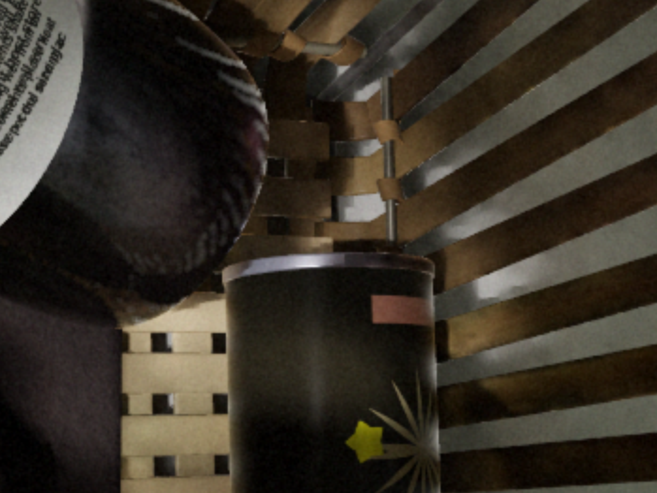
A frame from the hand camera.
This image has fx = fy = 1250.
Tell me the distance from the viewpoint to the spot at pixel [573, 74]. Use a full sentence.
Judging by eye, the spot at pixel [573, 74] is 12.2 in from the camera.

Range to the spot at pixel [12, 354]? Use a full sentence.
The camera depth at the spot at pixel [12, 354] is 9.3 in.

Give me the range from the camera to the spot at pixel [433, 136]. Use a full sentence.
The photo places the spot at pixel [433, 136] at a depth of 10.2 in.

